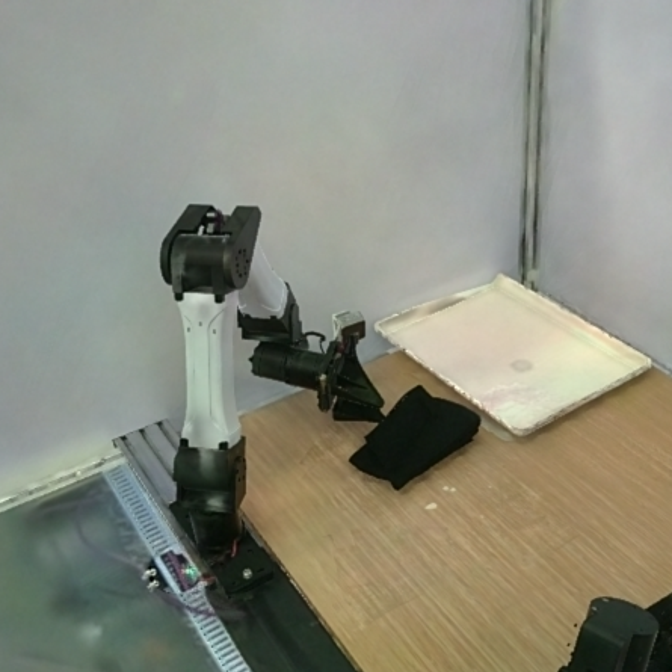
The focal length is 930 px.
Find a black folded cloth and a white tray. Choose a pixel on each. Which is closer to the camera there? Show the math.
Black folded cloth: at (428, 423), depth ≈ 137.5 cm
White tray: at (547, 370), depth ≈ 153.3 cm
Compare the depths: 137.5 < 153.3
Answer: black folded cloth
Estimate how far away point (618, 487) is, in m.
1.306
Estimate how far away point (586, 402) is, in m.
1.459
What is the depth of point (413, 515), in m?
1.286
